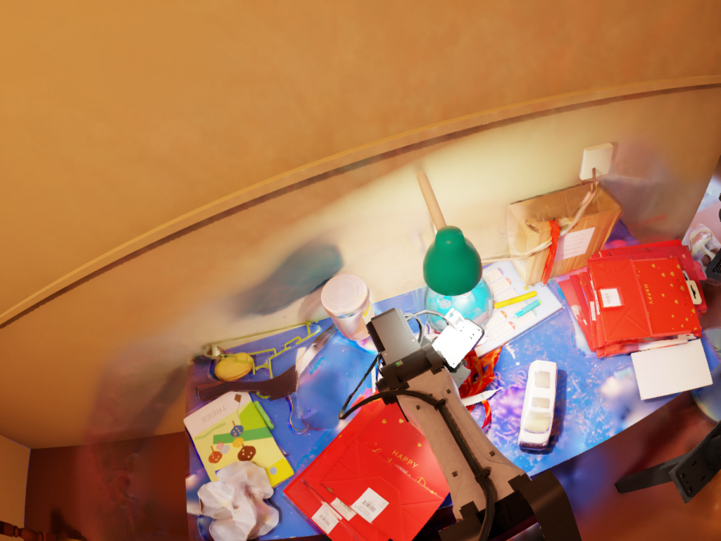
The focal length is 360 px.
For the log: distance between the flat red paper bag at x=683, y=259 and the red gift bag at x=653, y=289?
A. 14.9 centimeters
B. 7.2 centimeters
A

What is the depth value of the spot at x=28, y=308?
A. 24.0 centimeters
B. 14.9 centimeters
C. 38.7 centimeters
D. 62.4 centimeters
D

I wonder if the red gift bag at x=653, y=289 is further away from the camera than the spot at x=55, y=51.
A. No
B. Yes
B

Could you tell me how far apart the spot at x=28, y=308 and the spot at x=55, y=51 really are?
A. 32.6 centimeters
B. 65.0 centimeters
B

Can you tell how far the flat red paper bag at x=683, y=259 is from the camera?
A. 134.0 centimeters
B. 60.5 centimeters
C. 40.7 centimeters
D. 90.1 centimeters
B

does the spot at x=176, y=334 exceed 200 centimeters in distance from the camera
A. Yes
B. No
B

Where along the depth axis is the spot at x=284, y=289, counting from the camera?
A. 76.7 centimeters
B. 112.7 centimeters
C. 165.6 centimeters
D. 243.4 centimeters
A

